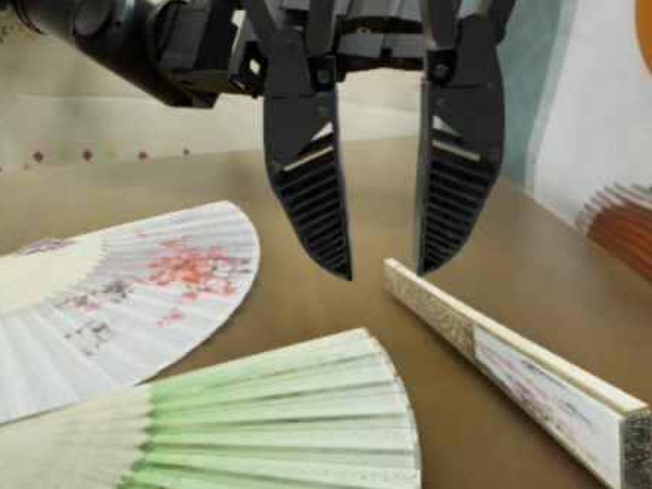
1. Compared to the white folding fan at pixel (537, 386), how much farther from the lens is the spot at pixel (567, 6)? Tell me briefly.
25.5 cm.
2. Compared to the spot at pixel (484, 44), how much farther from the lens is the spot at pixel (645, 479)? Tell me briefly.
4.6 cm.
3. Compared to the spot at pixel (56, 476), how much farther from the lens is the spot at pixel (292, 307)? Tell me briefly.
16.9 cm.
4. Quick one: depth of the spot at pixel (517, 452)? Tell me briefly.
Somewhere near 28.2 cm.
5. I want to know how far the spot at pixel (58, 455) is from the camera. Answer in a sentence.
The depth is 26.0 cm.
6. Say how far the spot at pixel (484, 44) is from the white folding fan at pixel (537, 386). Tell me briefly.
roughly 15.1 cm
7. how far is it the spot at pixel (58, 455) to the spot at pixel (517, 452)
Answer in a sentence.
They're about 18.4 cm apart.
